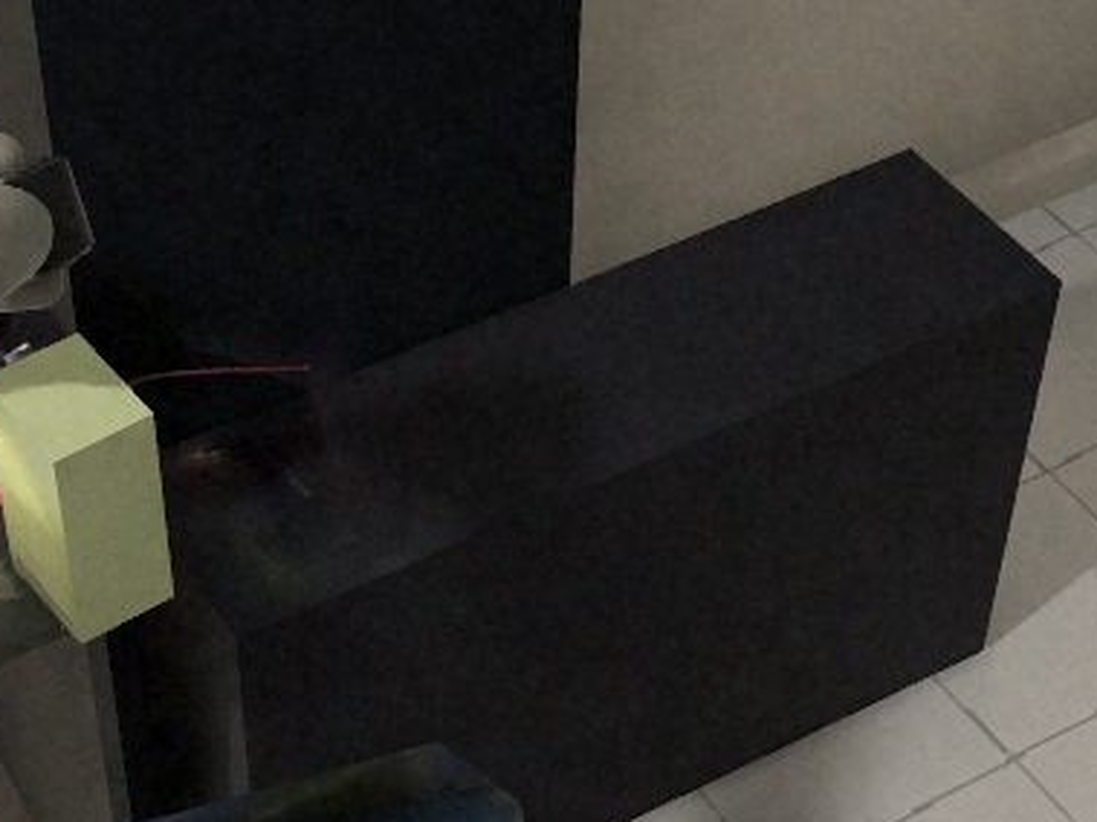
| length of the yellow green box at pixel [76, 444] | 23 cm |
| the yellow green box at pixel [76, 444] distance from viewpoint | 191 cm |
